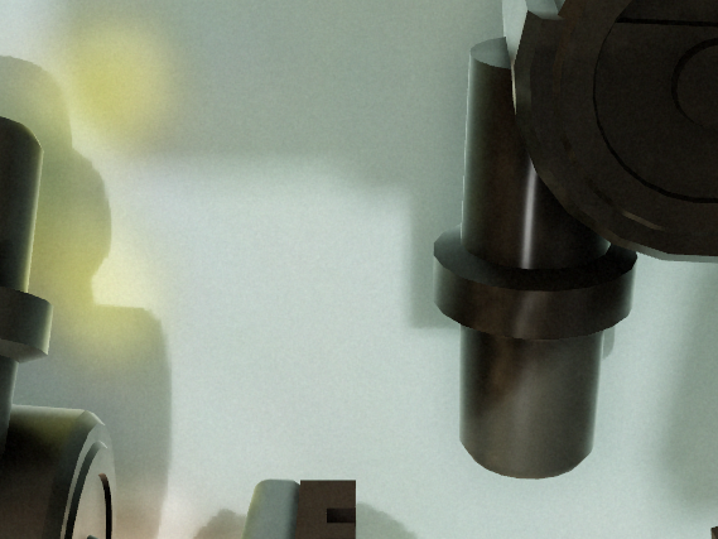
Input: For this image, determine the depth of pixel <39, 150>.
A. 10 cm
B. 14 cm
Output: B
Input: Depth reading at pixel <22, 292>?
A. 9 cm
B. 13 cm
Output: B
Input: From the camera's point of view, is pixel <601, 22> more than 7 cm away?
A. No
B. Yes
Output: B
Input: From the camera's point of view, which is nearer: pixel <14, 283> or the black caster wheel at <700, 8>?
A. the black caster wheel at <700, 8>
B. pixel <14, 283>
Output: A
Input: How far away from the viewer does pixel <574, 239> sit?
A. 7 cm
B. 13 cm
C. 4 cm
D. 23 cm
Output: B
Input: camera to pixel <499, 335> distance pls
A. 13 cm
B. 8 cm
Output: A
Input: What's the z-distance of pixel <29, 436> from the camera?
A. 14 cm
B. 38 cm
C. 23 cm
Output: A
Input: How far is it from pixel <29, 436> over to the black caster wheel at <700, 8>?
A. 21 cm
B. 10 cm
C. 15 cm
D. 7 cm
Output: D
